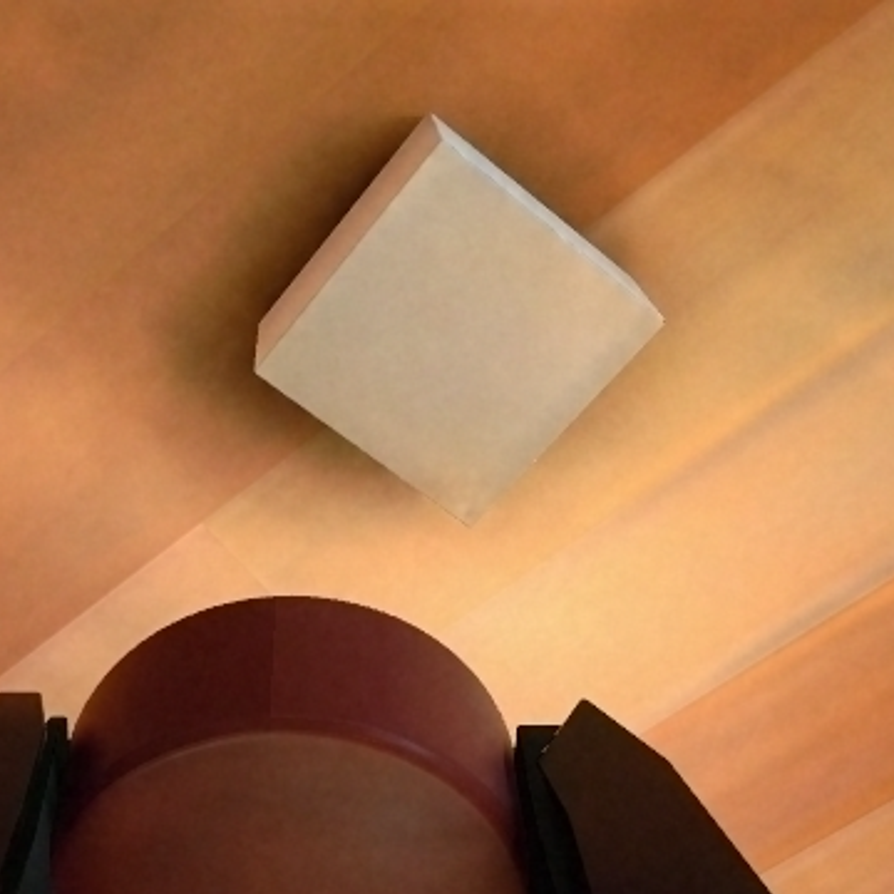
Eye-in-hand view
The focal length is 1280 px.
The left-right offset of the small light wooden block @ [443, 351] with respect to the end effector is 0.015 meters right.
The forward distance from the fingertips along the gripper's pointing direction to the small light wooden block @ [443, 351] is 0.031 meters.
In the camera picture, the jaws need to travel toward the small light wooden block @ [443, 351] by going up.
